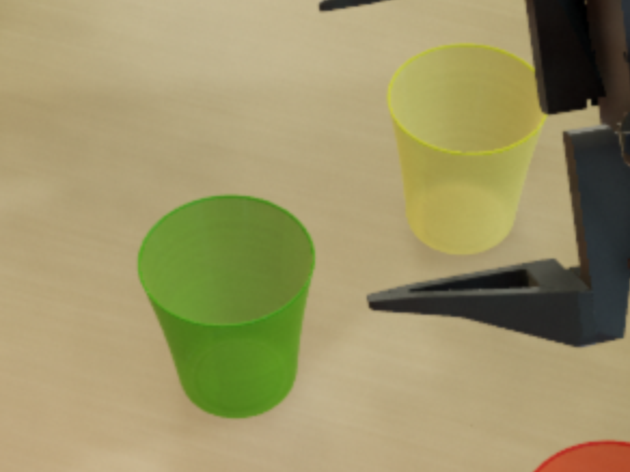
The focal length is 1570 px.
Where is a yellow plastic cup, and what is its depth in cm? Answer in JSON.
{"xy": [441, 110], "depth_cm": 79.2}
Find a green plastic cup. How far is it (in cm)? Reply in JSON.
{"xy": [238, 332], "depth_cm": 66.5}
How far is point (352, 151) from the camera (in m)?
0.84
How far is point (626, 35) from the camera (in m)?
0.51
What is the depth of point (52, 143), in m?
0.84
